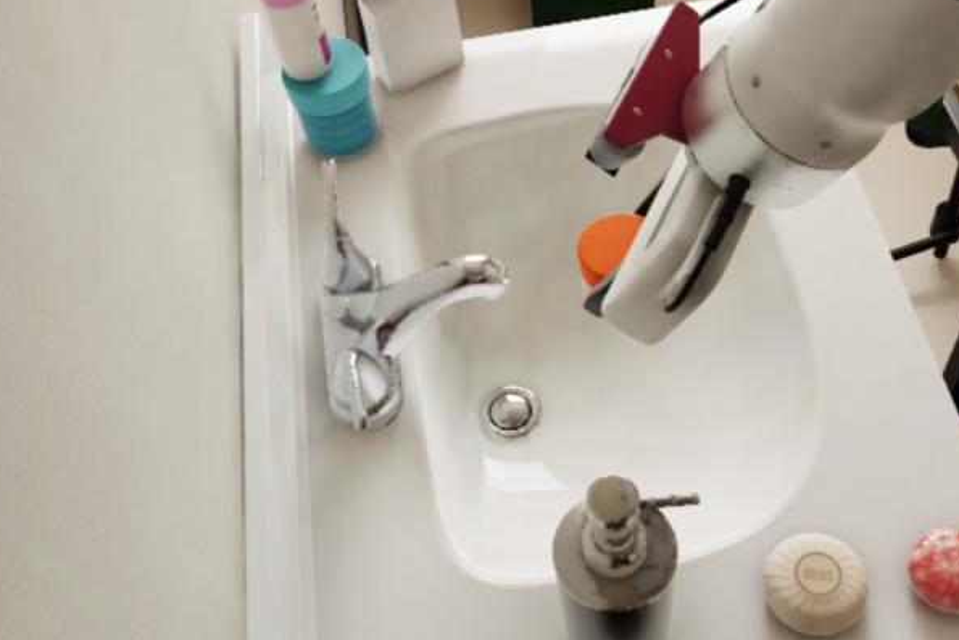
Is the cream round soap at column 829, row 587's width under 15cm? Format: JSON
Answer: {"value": true}
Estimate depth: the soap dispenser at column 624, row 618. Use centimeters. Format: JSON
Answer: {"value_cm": 59.2}
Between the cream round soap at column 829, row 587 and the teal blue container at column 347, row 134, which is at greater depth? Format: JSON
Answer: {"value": "teal blue container"}
